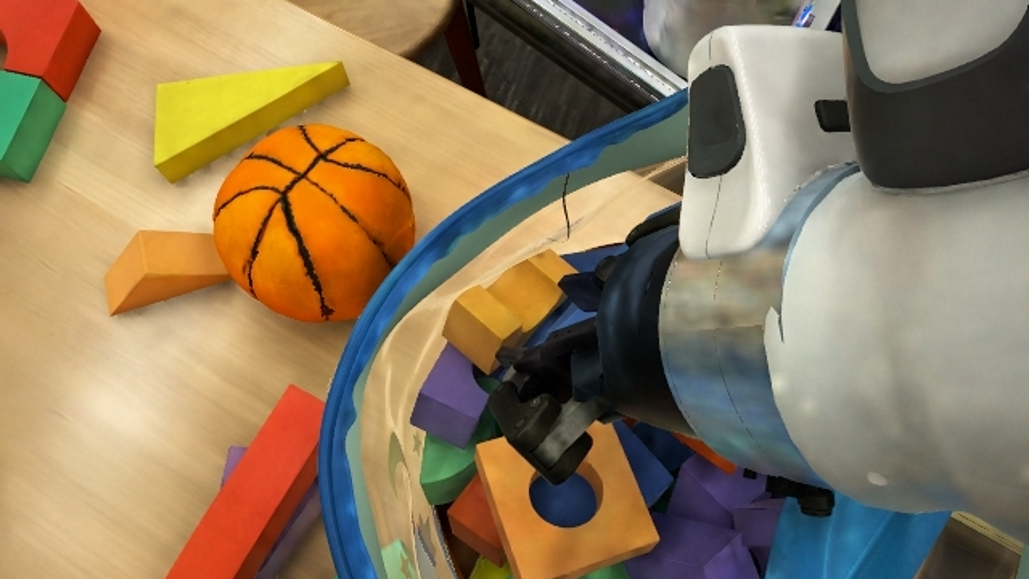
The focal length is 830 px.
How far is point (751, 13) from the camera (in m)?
0.70
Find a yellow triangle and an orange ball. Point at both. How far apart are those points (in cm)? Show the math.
Yellow triangle: pixel (195, 119), depth ≈ 64.8 cm
Orange ball: pixel (328, 240), depth ≈ 53.1 cm
Difference in the image plane ≈ 16.5 cm
Depth difference = 64.8 - 53.1 = 11.7 cm
Distance = √(difference in the image plane² + depth difference²) = √(16.5² + 11.7²) = 20.2 cm
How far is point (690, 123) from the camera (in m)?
0.24
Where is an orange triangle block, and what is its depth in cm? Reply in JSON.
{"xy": [171, 261], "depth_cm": 59.6}
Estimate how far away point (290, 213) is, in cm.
52.9
